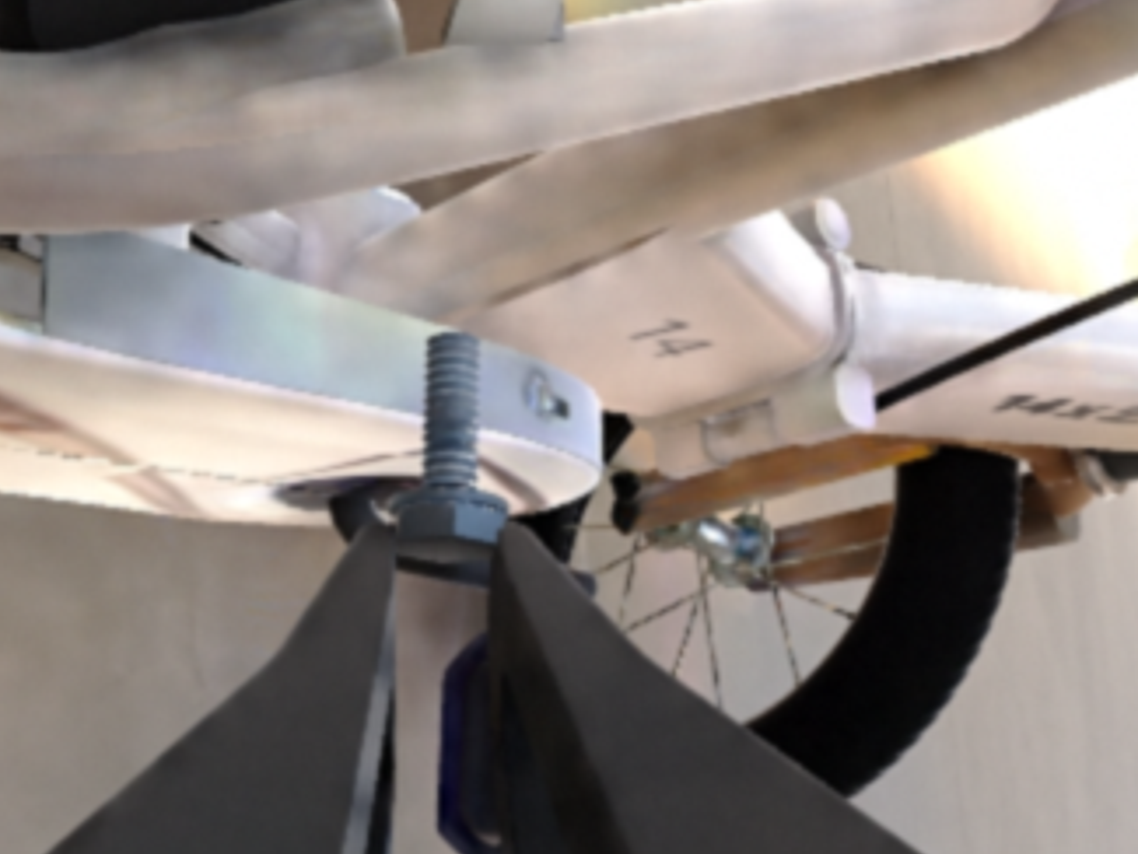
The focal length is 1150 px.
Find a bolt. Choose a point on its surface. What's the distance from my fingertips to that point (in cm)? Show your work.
Where the fingertips would meet: at (442, 573), depth ≈ 11.8 cm
Bolt: at (421, 523), depth ≈ 10.9 cm
Forward = object depth - fingertip depth = 10.9 - 11.8 = -0.9 cm
Right of the fingertips ≈ -0.2 cm
Down from the fingertips ≈ -0.6 cm
Distance = √(forward² + right² + down²) = √((-0.9)² + (-0.2)² + (-0.6)²) = 1.1 cm
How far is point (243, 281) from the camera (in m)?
0.210
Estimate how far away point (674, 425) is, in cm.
37.1
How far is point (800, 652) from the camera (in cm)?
131.3
